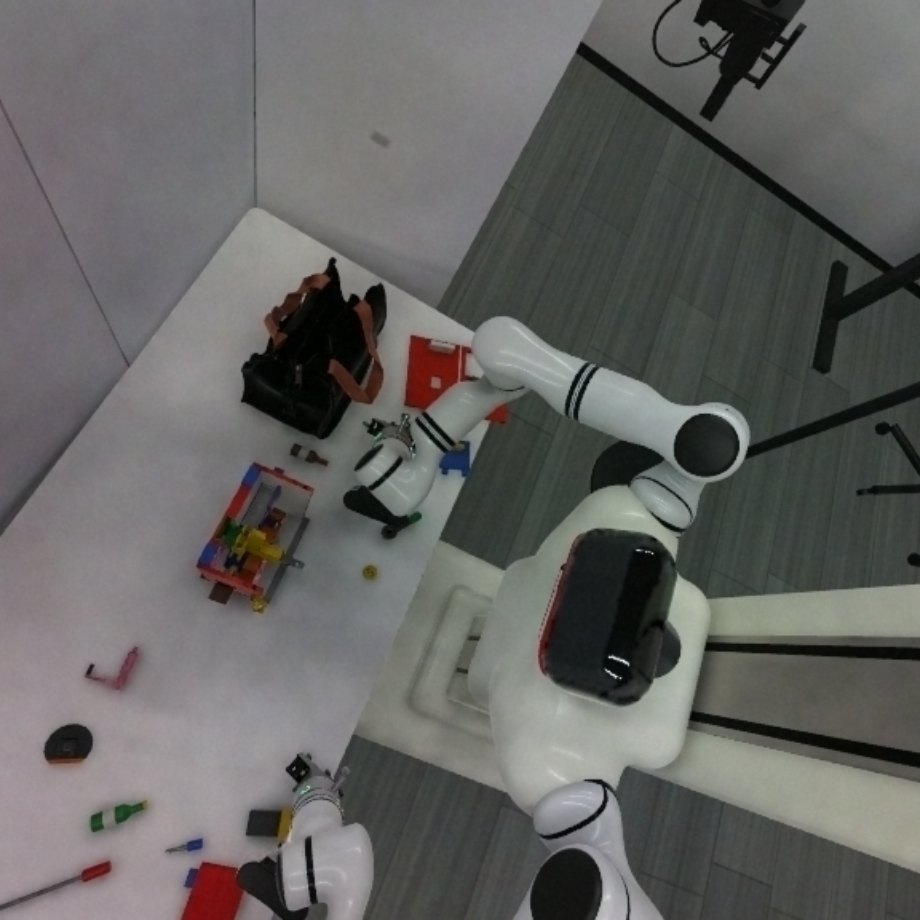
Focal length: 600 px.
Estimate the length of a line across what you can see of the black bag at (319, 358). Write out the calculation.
Real size ≈ 24.7 cm
Edges: (287, 424), (352, 293)
Apparent size = sqrt((352 - 287)^2 + (424 - 293)^2) = 146 px
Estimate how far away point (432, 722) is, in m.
1.407
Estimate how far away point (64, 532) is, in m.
0.888
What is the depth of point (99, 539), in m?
0.902
